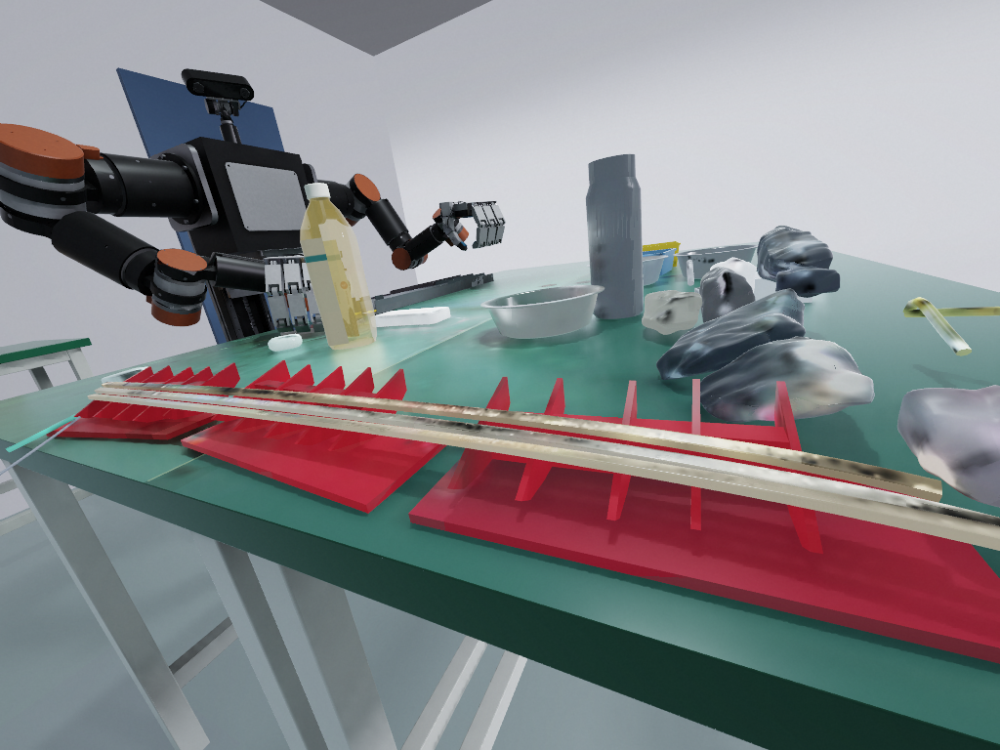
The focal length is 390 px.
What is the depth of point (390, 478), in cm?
20.9
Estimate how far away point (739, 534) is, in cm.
13.9
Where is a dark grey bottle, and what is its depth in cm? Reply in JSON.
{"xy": [613, 252], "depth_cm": 50.6}
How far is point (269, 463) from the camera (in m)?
0.243
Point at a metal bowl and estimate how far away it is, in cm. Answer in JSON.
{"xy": [539, 320], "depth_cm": 46.6}
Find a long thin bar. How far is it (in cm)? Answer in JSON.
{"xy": [913, 485], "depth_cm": 11.8}
